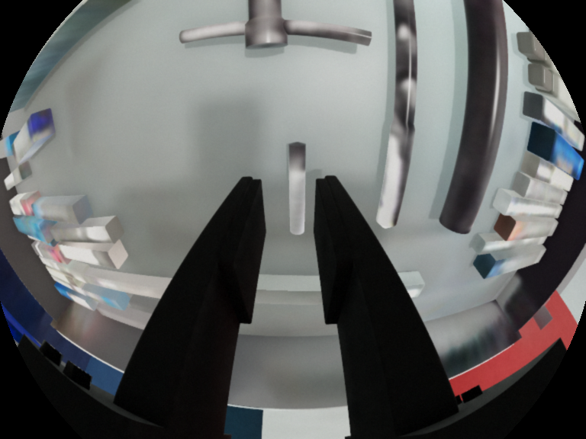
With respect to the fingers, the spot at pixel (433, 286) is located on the right.
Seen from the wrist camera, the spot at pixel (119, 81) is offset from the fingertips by 0.077 metres left.
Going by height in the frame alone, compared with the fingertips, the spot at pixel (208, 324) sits lower.
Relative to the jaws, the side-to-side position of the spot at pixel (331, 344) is 0.034 metres right.
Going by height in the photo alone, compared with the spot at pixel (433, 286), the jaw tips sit higher.
